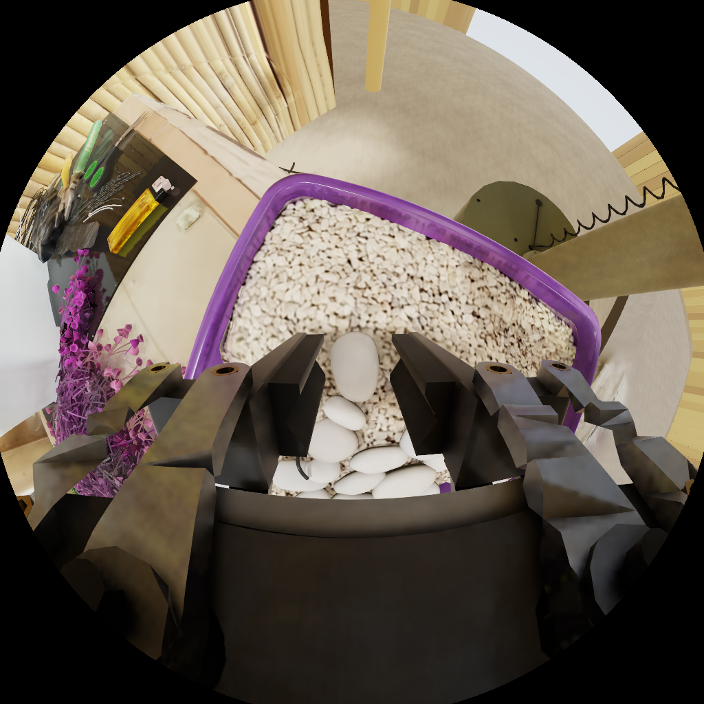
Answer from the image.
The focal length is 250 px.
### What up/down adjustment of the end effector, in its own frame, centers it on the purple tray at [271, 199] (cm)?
7.9 centimetres up.

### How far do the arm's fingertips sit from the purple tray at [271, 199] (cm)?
Approx. 9.4 centimetres.

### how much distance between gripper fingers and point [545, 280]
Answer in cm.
Approx. 11.8 centimetres.

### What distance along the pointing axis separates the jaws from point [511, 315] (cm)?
Approx. 2.6 centimetres.

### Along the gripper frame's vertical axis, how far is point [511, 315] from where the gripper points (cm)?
1.8 centimetres up.

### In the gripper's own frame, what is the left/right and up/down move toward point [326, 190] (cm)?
1.6 centimetres left / 8.3 centimetres up.

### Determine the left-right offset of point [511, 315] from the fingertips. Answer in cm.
9.3 centimetres right.

